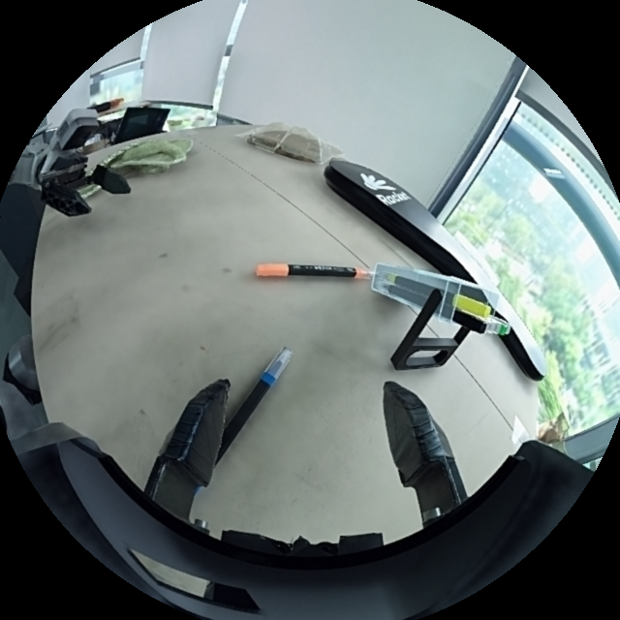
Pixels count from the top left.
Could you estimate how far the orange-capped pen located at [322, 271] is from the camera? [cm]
approx. 24.7 cm
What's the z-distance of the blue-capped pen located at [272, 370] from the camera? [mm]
approx. 168 mm
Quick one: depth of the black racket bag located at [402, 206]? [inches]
approx. 14.6 in
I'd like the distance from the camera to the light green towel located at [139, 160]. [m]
approx. 0.262 m
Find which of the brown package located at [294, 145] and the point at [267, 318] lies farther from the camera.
the brown package located at [294, 145]
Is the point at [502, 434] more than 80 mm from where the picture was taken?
yes
